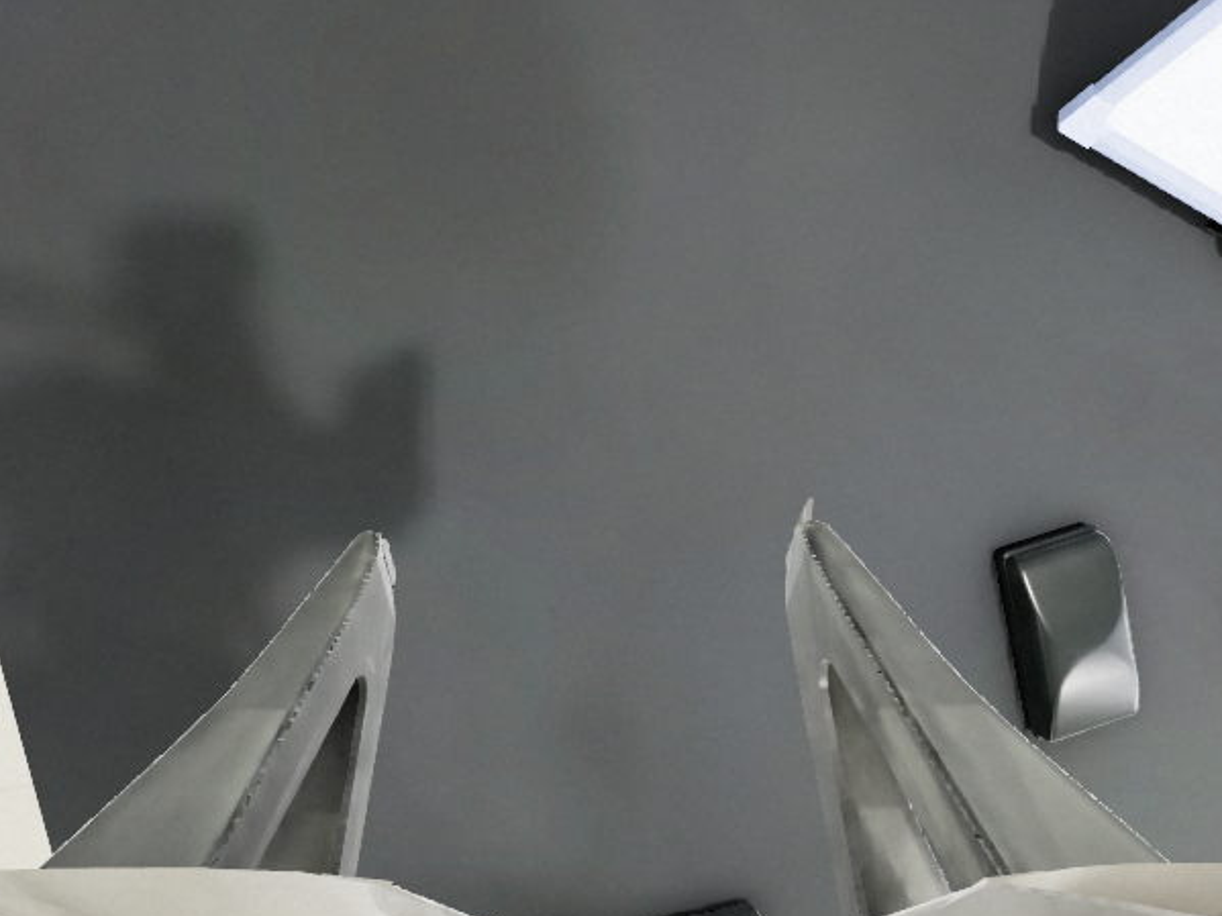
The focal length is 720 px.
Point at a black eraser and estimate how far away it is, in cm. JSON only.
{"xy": [1100, 678], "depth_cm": 37.1}
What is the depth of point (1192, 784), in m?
0.41
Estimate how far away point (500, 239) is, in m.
0.33
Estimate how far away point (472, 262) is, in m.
0.33
